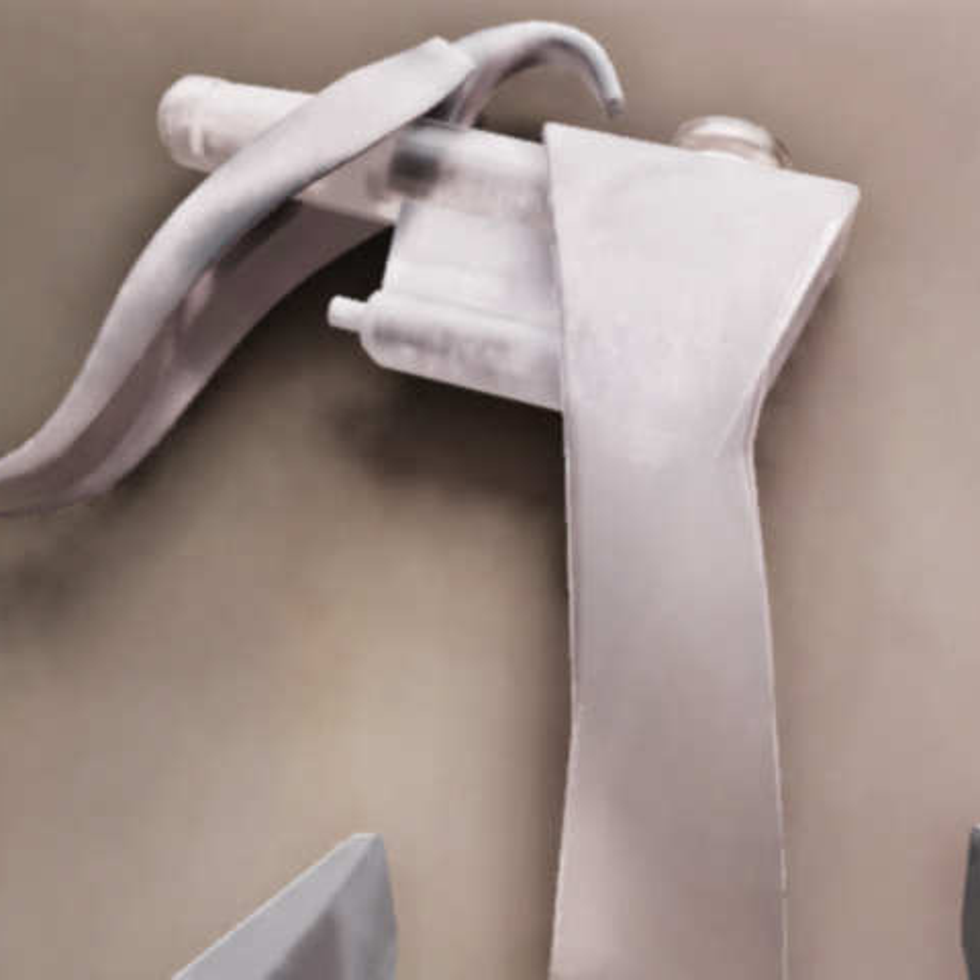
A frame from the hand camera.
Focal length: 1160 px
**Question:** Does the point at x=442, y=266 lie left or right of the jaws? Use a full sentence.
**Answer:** With respect to the fingers, the point at x=442, y=266 is located on the left.

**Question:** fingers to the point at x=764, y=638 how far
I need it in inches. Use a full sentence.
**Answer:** The point at x=764, y=638 is located 1.0 inches from the end effector's fingertips.

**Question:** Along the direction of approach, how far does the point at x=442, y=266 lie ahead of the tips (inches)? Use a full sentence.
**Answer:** The axial distance from the jaws to the point at x=442, y=266 is 2.0 inches.

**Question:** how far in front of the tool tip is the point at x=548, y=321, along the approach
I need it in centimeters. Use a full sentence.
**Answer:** The forward distance from the fingertips along the gripper's pointing direction to the point at x=548, y=321 is 4.7 centimeters.

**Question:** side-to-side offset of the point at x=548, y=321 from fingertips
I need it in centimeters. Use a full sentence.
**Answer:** For the fingers to line up with the point at x=548, y=321, the hand should shift 1.5 centimeters to the left.

